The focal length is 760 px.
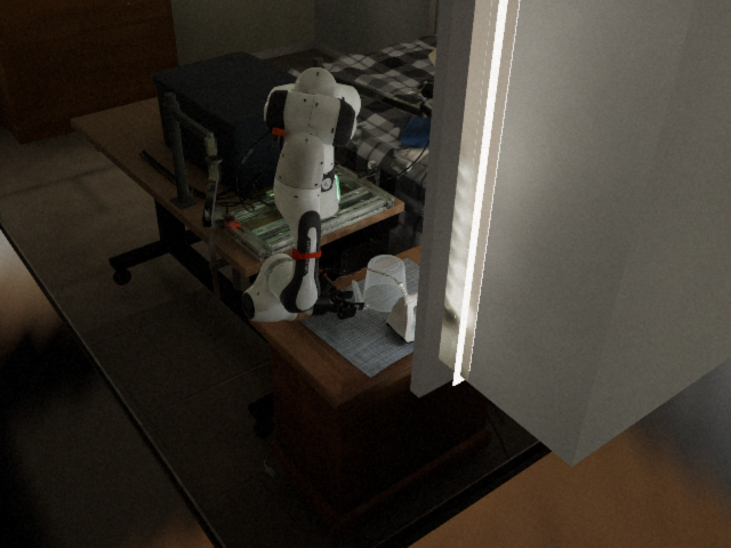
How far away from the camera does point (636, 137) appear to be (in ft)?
3.80

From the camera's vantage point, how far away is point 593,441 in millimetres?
1549

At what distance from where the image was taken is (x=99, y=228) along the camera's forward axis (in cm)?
359.7

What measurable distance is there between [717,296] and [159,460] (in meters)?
1.74

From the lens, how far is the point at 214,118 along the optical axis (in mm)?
2321

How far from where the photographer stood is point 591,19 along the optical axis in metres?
1.15

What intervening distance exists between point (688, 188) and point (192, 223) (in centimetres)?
147.8

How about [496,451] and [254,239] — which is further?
[496,451]

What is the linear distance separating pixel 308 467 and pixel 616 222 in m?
1.31

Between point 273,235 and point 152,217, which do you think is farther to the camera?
point 152,217

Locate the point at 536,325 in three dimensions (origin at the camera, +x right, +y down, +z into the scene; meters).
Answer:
(0.334, 0.102, 1.487)

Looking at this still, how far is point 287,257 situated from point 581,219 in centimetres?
81.8

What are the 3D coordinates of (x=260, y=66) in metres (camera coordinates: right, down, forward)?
(-0.363, -0.721, 2.642)

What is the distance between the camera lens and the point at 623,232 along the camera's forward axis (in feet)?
4.06

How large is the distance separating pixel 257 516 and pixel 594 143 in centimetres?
158.2

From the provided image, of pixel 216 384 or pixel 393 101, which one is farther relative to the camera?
pixel 216 384

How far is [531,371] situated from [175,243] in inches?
82.88

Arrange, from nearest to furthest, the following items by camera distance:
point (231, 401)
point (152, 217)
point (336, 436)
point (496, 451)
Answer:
point (336, 436), point (496, 451), point (231, 401), point (152, 217)

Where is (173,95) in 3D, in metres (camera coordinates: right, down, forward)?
(-0.552, -0.512, 2.177)

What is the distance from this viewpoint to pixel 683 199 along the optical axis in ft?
4.18

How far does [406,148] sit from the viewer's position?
9.461ft

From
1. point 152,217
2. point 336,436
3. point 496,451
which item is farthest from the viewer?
point 152,217

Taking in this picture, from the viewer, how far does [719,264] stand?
1507mm
